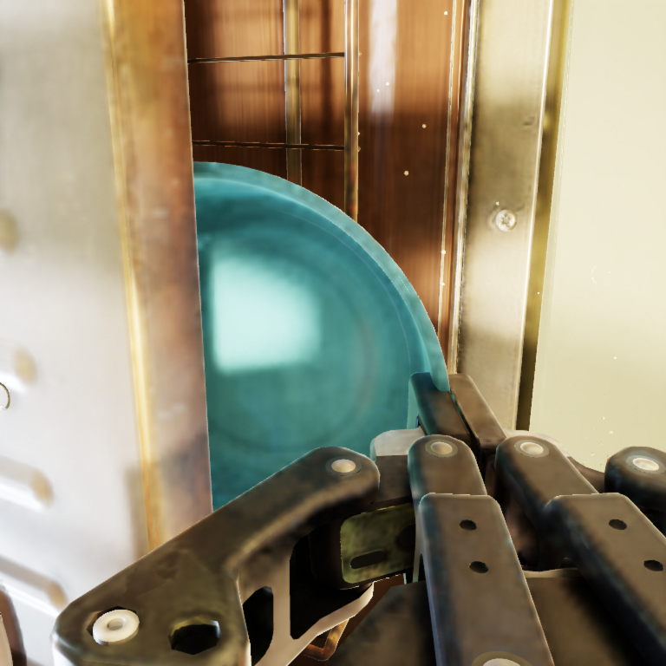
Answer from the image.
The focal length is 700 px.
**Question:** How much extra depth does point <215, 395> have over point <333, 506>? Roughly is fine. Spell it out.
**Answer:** ten centimetres

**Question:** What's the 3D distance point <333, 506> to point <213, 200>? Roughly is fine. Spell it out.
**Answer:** ten centimetres

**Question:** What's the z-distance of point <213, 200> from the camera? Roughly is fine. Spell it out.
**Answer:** nineteen centimetres

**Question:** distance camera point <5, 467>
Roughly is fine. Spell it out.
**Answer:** sixteen centimetres

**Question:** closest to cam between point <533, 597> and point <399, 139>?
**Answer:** point <533, 597>

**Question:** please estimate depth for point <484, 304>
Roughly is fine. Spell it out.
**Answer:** twenty-nine centimetres

